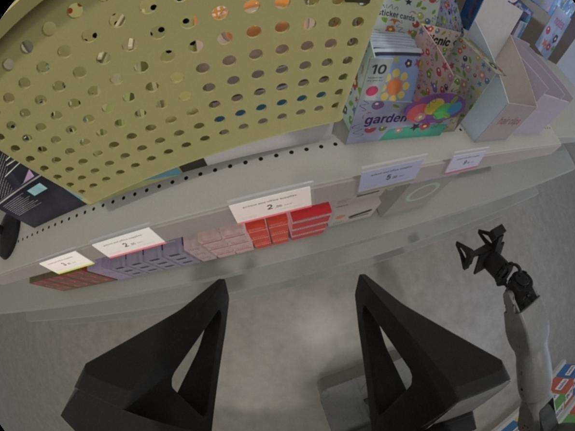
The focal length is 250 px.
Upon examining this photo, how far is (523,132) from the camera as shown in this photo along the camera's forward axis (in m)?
0.29

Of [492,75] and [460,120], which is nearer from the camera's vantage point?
[492,75]

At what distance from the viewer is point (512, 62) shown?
0.692 ft

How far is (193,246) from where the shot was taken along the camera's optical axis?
42.2 centimetres

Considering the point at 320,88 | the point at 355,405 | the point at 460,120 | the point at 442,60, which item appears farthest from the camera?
the point at 355,405

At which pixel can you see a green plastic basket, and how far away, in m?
(190, 124), 0.157 m

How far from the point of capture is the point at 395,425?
53mm

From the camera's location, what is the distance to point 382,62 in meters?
0.16

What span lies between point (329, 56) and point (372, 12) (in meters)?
0.04

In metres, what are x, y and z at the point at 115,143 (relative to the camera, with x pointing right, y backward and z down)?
(-0.183, -0.210, -0.077)

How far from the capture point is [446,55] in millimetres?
235

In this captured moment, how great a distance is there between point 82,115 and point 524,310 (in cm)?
73.6

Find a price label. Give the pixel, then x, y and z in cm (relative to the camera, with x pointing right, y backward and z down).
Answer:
(394, 175), at (12.0, -25.6, -4.6)

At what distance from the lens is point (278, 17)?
0.10m

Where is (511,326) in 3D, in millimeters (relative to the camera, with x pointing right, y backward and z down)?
(524, -361, 257)

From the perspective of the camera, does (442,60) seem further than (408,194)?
No

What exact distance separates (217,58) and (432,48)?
0.774ft

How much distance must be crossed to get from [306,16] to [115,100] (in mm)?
118

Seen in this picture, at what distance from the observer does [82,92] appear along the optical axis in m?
0.09

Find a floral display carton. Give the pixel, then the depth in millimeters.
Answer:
(369,83), 184 millimeters
